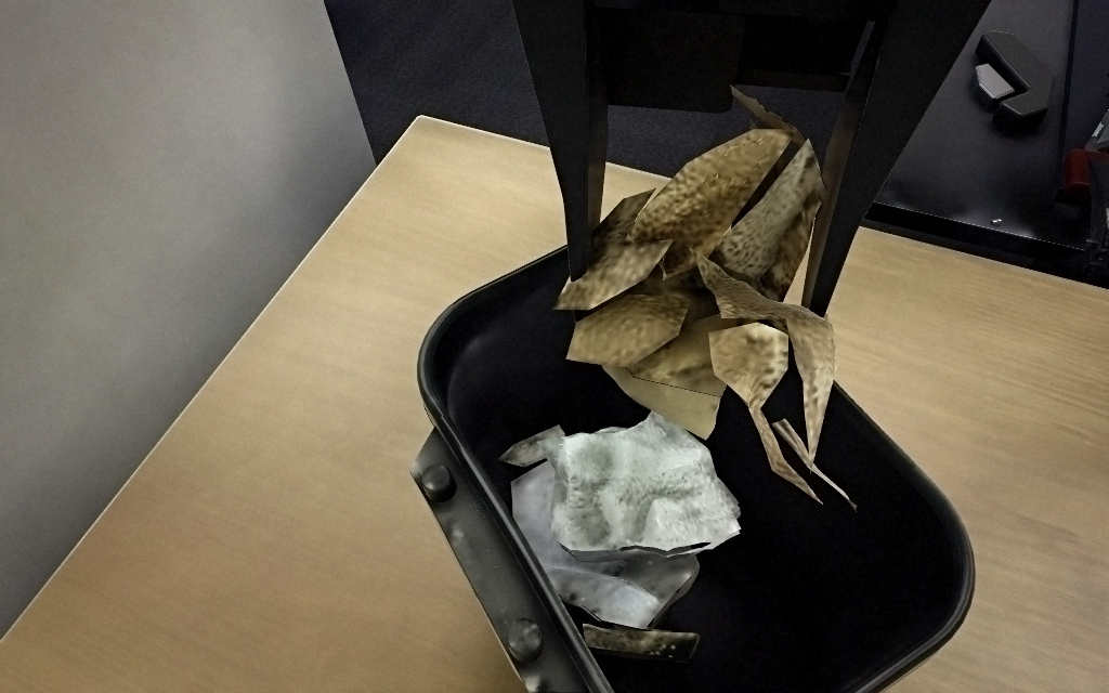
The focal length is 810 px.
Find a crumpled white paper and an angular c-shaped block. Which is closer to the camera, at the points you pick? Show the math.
Crumpled white paper: at (622, 495), depth ≈ 28.8 cm
Angular c-shaped block: at (1026, 96), depth ≈ 62.3 cm
Comparison: 28.8 < 62.3
Closer: crumpled white paper
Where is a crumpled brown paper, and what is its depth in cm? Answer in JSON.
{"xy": [659, 319], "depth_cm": 22.5}
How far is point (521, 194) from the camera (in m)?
0.578
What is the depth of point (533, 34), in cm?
20.3
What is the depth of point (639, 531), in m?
0.292
